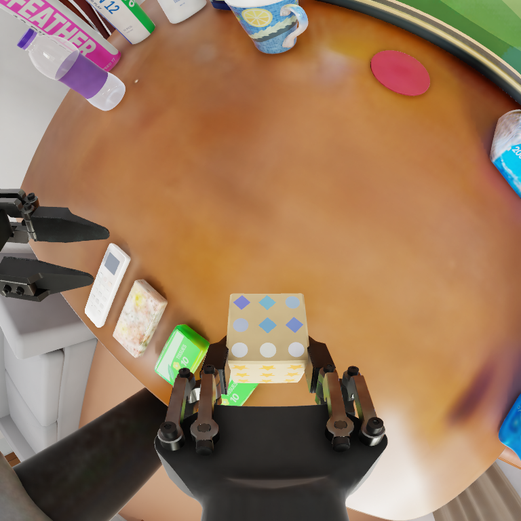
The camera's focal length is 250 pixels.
Operator: Give the lateral move that would center the gripper on the floral rectangular box near (128, 332).
1. right by 18.9 cm
2. left by 18.9 cm
Robot: 2. left by 18.9 cm
Operator: End effector frame, image vertical: up or down toward the clear water bottle near (67, 64)?
1. down
2. up
Robot: 2. up
Operator: lateral delta fingertips to the red round coaster near (403, 68)
1. right by 19.3 cm
2. left by 19.3 cm
Robot: 1. right by 19.3 cm
Operator: Checking alignment with the clear water bottle near (67, 64): does the arm go left or right?
1. left
2. right
Robot: 1. left
Operator: up or down, tool frame, gripper line to the floral rectangular box near (128, 332), how far
1. down by 7.1 cm
2. up by 7.1 cm
Robot: 1. down by 7.1 cm
Operator: Along the approach direction, how far is the floral rectangular box near (128, 332) past the fingertips?
1. 16.9 cm
2. 7.0 cm
3. 10.8 cm
Robot: 3. 10.8 cm
